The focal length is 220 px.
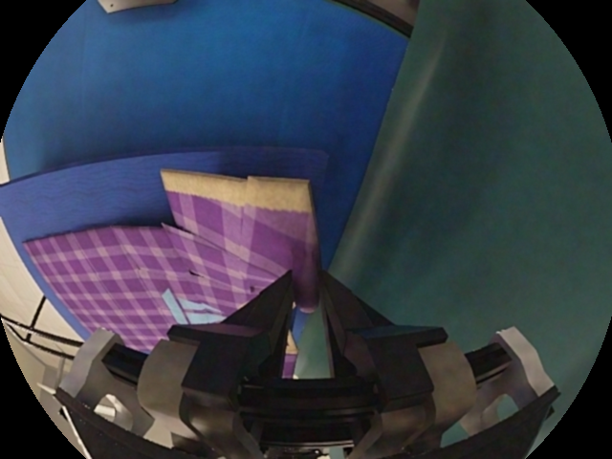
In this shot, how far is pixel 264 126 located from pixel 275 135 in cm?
2.0

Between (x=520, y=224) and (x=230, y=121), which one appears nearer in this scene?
(x=520, y=224)

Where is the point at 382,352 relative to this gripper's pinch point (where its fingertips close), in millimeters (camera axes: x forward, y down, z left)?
(-82, -4, -17)

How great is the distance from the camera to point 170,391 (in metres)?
0.031

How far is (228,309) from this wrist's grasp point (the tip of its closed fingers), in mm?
179

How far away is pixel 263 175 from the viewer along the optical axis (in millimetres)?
200

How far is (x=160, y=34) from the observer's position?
0.142 meters

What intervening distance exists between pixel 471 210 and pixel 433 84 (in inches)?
7.37

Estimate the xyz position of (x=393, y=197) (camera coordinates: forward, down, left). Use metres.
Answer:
(0.334, -0.052, -0.142)

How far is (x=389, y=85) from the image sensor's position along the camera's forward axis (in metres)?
0.261

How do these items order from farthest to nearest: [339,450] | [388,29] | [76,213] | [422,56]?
[339,450] → [422,56] → [388,29] → [76,213]

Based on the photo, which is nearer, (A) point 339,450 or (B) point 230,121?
(B) point 230,121

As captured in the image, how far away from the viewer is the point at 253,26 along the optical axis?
6.83 inches

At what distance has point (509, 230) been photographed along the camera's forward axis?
163 millimetres

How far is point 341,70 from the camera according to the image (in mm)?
236

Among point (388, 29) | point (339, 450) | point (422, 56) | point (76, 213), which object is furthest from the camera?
point (339, 450)

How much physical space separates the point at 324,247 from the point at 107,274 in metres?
0.365

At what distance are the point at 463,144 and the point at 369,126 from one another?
0.463 ft

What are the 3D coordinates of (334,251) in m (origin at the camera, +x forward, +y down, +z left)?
(0.431, 0.045, -0.056)

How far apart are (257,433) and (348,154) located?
33.3 centimetres

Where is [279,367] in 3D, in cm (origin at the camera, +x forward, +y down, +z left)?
(8.0, 5.8, 1.1)

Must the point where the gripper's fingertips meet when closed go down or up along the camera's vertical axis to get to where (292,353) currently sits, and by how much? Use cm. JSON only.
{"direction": "down", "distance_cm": 16.3}

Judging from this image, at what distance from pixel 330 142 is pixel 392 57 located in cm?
16.6

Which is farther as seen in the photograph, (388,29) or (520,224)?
(388,29)

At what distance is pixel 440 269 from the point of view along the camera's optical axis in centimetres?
25.4

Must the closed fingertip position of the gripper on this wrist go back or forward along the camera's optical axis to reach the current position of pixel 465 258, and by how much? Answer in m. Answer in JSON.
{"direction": "forward", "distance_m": 0.093}

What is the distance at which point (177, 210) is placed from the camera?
0.476ft
